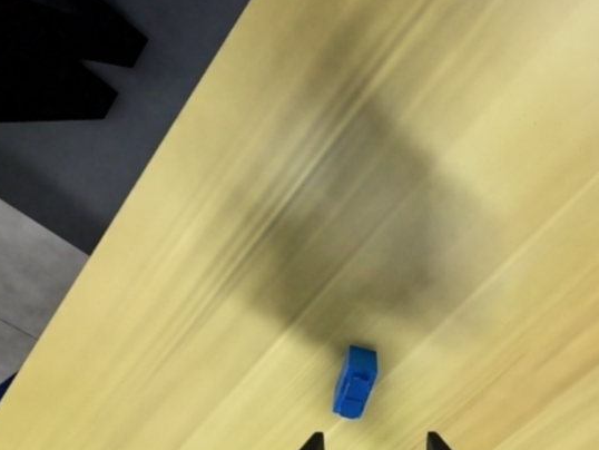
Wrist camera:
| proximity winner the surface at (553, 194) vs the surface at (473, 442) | The surface at (553, 194). |
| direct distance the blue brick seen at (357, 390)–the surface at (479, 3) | 17.6 cm. |
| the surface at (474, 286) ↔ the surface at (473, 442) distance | 10.8 cm. |
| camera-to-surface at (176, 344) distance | 21.9 cm. |
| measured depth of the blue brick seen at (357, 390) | 18.1 cm. |
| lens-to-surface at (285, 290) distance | 20.0 cm. |
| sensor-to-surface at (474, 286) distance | 18.2 cm. |
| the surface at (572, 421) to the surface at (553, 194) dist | 14.4 cm. |
